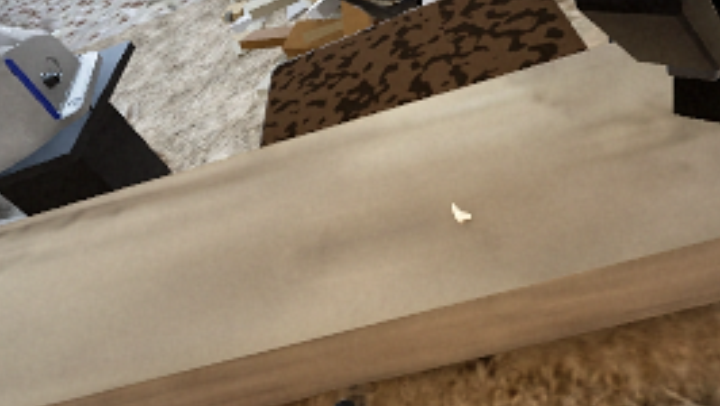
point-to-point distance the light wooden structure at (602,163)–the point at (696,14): 14.7 centimetres
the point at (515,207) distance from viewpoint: 26.4 centimetres
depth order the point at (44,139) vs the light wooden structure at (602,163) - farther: The point at (44,139)
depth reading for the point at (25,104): 61.7 centimetres
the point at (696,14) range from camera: 12.0 centimetres
